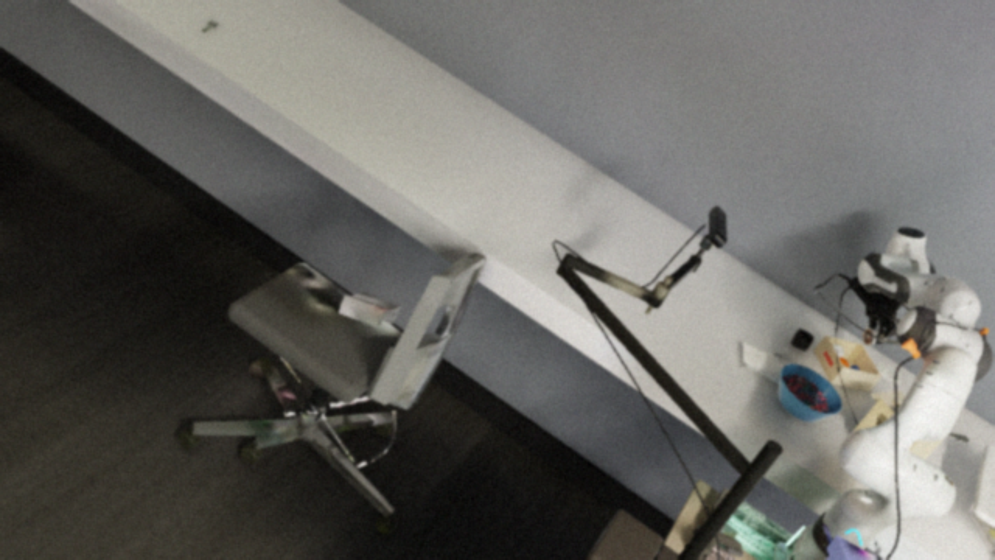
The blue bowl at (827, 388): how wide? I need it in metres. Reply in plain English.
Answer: It's about 0.17 m across.
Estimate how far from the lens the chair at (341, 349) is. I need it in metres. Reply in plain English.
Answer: Roughly 2.91 m from the viewpoint.
